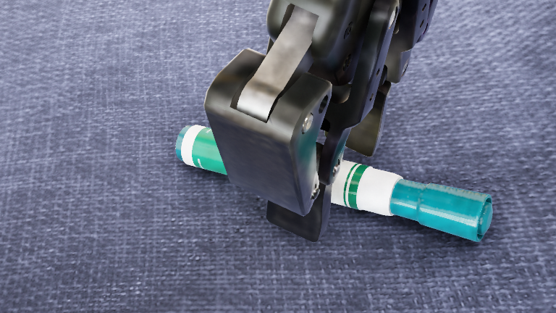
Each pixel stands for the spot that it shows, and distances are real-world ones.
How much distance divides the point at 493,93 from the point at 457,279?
0.103m

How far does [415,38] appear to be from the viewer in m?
0.295

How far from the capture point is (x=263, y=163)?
0.247m

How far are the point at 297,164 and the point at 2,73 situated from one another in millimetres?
267

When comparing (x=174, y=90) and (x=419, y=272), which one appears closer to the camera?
(x=419, y=272)

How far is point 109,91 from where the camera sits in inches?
16.96

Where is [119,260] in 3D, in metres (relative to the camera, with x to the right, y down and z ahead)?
(-0.062, 0.041, 0.348)

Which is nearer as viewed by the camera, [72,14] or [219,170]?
[219,170]

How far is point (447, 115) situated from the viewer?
0.379 meters

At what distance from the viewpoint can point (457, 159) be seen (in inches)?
14.14

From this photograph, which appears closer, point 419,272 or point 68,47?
point 419,272

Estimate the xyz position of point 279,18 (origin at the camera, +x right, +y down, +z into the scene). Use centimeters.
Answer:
(0.0, -3.7, 23.7)

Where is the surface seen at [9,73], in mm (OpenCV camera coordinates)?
(-138, -43, 456)

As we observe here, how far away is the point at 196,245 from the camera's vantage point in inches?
13.68

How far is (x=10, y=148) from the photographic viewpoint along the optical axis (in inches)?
16.17

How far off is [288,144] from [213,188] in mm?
147

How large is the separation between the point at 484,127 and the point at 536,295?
8.9 cm

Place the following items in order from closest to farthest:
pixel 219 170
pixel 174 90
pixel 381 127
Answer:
1. pixel 381 127
2. pixel 219 170
3. pixel 174 90

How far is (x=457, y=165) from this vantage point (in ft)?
1.170

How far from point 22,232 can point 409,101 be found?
17.4 cm

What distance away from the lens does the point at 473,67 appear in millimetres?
400

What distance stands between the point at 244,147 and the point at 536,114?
6.83 inches

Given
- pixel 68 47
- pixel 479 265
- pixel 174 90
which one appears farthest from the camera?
pixel 68 47
